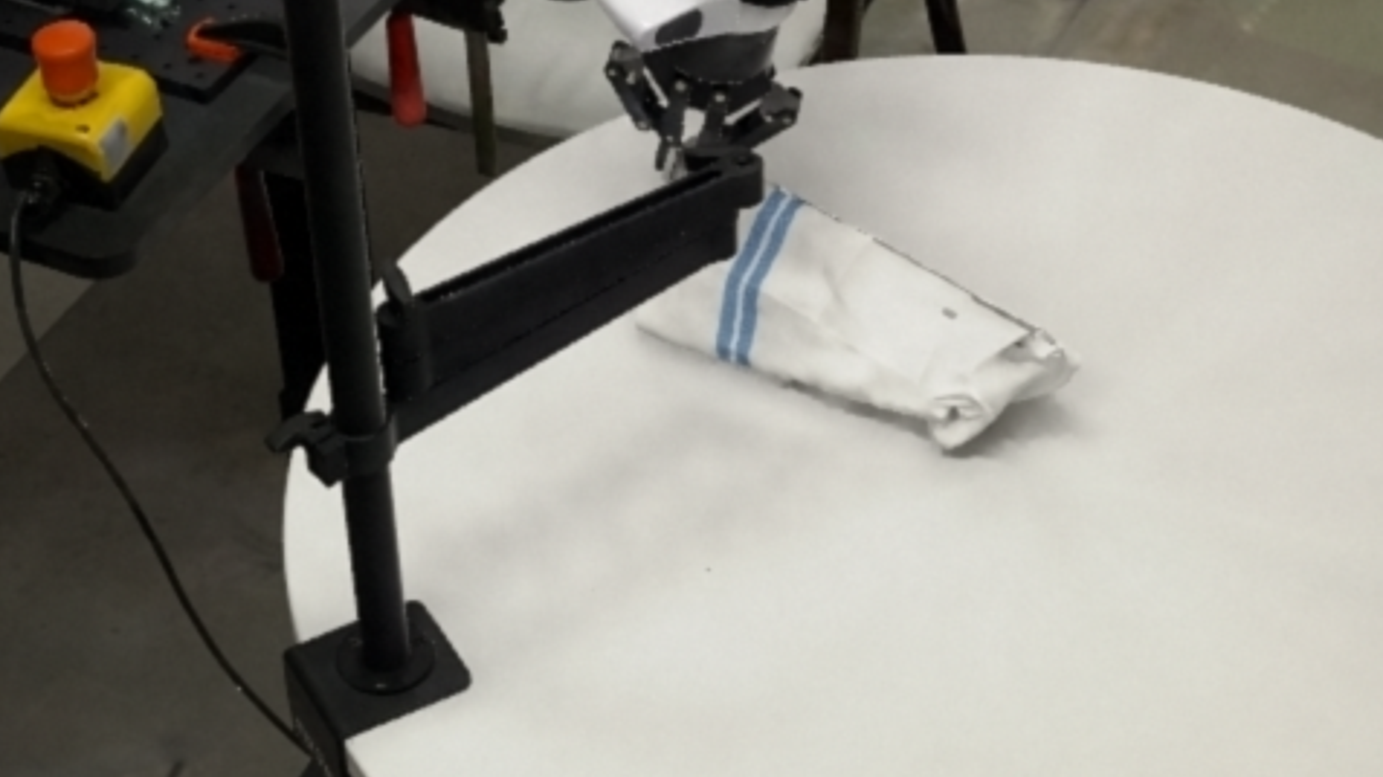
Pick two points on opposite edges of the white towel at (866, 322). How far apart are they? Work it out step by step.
Actual span ≈ 10.1 cm
Endpoints: (829, 393), (903, 252)
Apparent span = √((903 - 829)² + (393 - 252)²) = 159 px
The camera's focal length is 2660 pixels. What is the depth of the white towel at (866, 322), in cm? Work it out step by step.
Distance = focal length × actual span / apparent span = 2660 × 10.1 / 159 = 169.0 cm
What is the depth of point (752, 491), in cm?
163.1
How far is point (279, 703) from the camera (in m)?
2.425
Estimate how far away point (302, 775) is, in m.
2.279
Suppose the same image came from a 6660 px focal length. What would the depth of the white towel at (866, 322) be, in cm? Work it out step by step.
Distance = focal length × actual span / apparent span = 6660 × 10.1 / 159 = 423.1 cm
